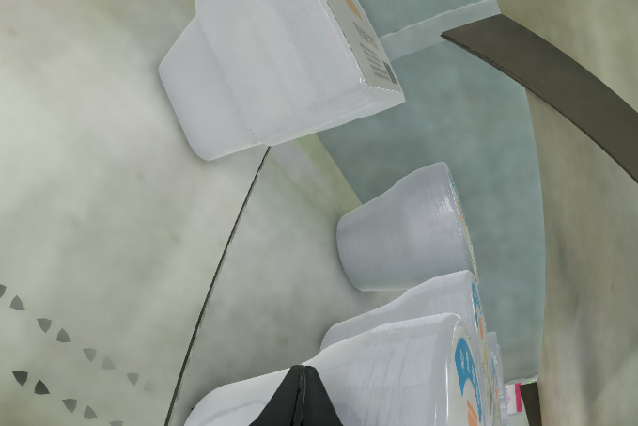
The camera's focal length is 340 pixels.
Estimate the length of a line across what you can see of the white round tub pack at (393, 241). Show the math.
Actual size ≈ 13.9 cm
Opposite edges: (340, 256), (465, 221)
Size in pixels = √((465 − 340)² + (256 − 221)²) = 130 px
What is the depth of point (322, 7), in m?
0.130
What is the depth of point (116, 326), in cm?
13.8
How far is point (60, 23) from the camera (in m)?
0.125
